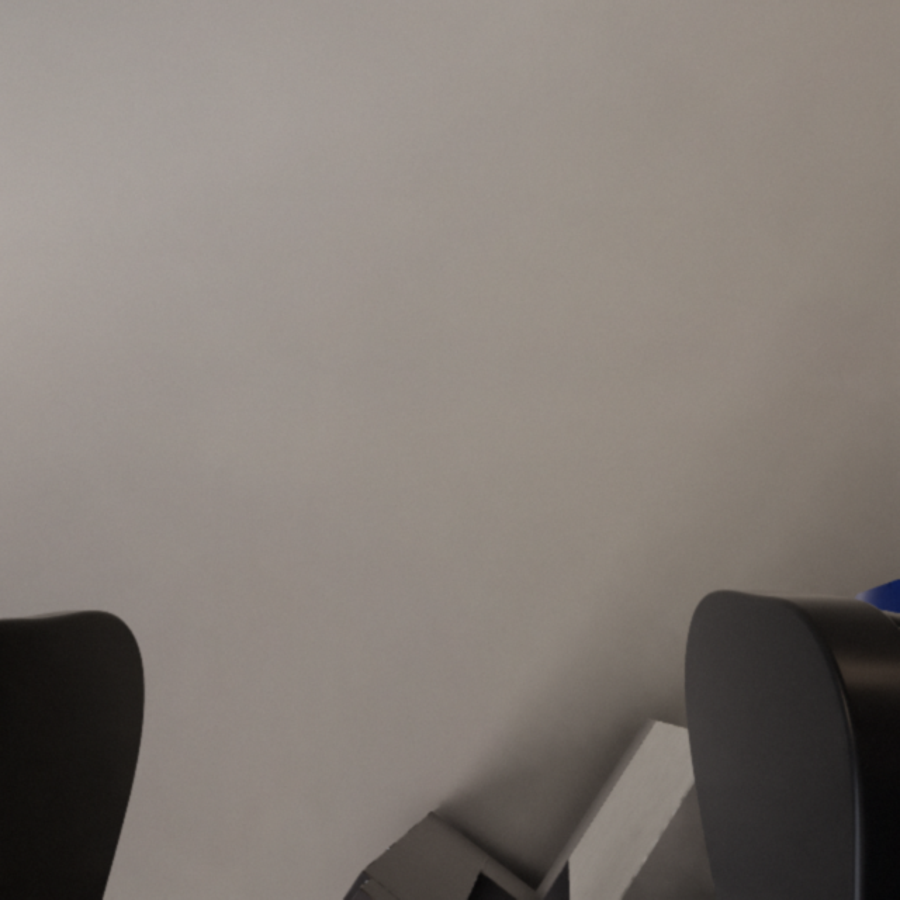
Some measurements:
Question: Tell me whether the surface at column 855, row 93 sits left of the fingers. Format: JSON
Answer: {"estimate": false}

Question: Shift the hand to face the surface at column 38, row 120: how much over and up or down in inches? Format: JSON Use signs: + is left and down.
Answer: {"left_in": 5.9, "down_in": -3.0}

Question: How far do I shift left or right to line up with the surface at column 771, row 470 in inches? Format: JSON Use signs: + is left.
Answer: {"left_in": -3.9}

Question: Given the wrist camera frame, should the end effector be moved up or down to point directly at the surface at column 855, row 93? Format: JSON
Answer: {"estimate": "up"}

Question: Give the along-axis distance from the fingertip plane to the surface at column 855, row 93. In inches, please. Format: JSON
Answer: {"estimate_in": 9.2}

